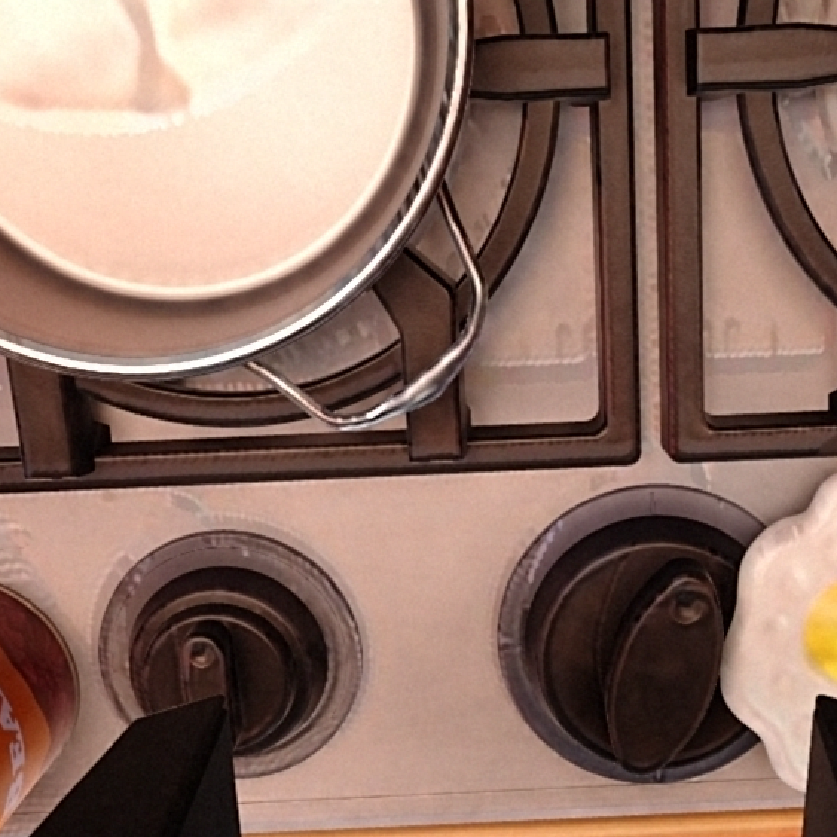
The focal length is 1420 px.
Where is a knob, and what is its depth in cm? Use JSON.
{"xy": [641, 608], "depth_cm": 24.4}
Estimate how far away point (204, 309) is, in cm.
22.8
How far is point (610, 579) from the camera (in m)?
0.252
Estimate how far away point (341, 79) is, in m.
0.220
